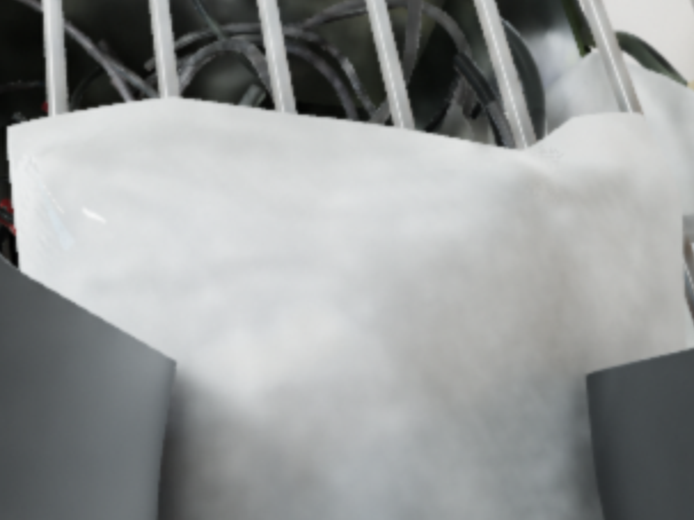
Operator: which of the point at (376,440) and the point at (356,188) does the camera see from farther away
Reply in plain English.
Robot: It would be the point at (356,188).
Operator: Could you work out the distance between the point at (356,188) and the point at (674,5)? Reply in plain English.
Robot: About 78.2 cm.
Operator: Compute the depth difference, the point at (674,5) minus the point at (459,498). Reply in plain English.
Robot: 69.8 cm behind.
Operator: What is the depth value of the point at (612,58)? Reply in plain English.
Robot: About 14.7 cm.
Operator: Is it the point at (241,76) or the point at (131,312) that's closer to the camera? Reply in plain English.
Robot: The point at (131,312) is closest.
